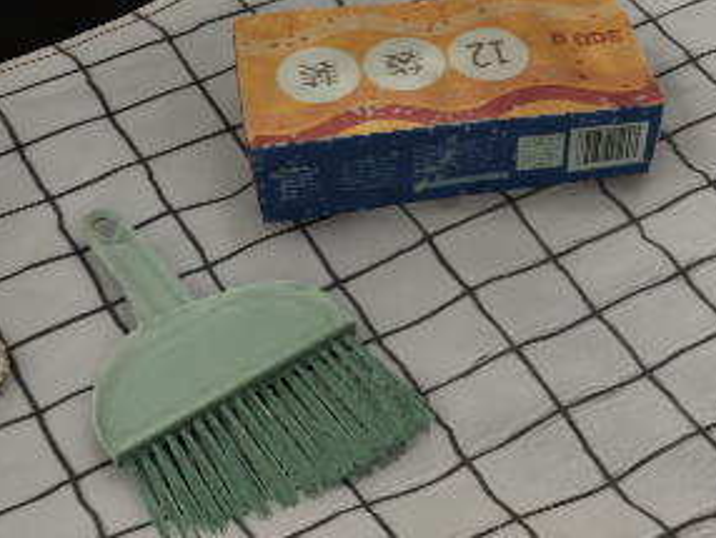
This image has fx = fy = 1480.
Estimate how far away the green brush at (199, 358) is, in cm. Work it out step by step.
Real size ~ 11.3 cm
Endpoints: (95, 424), (315, 287)
Apparent size = sqrt((315 - 95)**2 + (424 - 287)**2) = 259 px
Distance = focal length * real size / apparent size = 1480 * 11.3 / 259 = 64.6 cm
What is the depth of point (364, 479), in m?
0.622
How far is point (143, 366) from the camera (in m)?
0.640
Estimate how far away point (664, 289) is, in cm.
70.3
